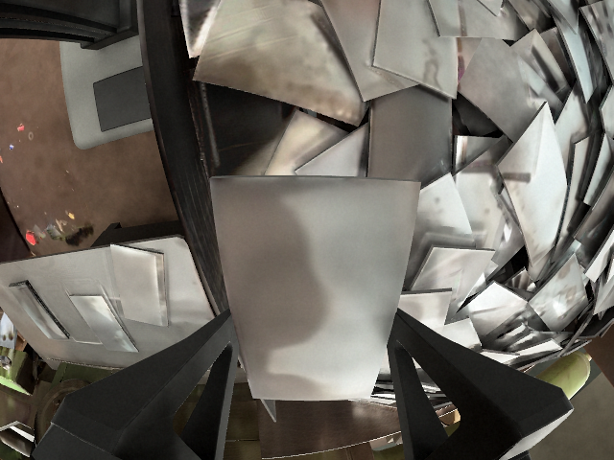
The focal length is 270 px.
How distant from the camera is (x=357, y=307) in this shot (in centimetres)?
9.2

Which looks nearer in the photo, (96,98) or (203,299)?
(203,299)

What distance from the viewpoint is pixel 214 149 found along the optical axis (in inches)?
5.63

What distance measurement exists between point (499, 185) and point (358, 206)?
0.151m

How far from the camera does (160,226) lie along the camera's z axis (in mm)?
847

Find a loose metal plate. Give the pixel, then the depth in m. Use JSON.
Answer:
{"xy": [318, 270], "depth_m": 0.086}

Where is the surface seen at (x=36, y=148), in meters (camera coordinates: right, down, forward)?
(-1.116, -0.339, 0.653)

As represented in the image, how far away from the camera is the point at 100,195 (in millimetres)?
829

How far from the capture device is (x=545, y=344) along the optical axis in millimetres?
172

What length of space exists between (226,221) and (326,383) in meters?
0.091

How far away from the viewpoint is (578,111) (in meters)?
0.114

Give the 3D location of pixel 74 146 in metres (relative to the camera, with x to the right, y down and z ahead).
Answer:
(-0.890, -0.321, 0.707)

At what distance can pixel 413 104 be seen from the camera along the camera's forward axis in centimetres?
13.7

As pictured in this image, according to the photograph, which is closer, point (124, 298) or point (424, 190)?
point (424, 190)

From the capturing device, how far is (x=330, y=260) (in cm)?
8.4

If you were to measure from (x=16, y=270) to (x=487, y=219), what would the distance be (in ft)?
1.776

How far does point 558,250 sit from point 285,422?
14.52 inches

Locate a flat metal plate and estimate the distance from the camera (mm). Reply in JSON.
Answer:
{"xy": [355, 35], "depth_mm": 115}

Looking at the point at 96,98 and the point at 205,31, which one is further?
the point at 96,98
